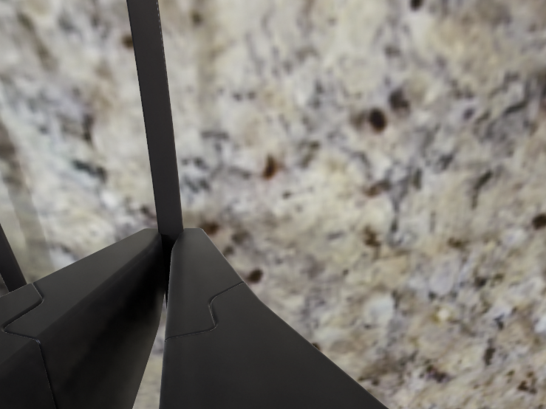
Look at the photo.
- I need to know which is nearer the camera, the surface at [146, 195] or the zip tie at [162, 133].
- The zip tie at [162, 133], it seems.
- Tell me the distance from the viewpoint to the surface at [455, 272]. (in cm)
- It's about 16.2 centimeters away.
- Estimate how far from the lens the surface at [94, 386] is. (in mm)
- Maybe 75 millimeters.
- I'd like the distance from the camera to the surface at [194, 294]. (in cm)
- That's 7.3 centimeters.
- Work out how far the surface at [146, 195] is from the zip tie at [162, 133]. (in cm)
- About 4.3 centimeters.
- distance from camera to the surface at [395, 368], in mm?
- I'd estimate 177 millimeters.
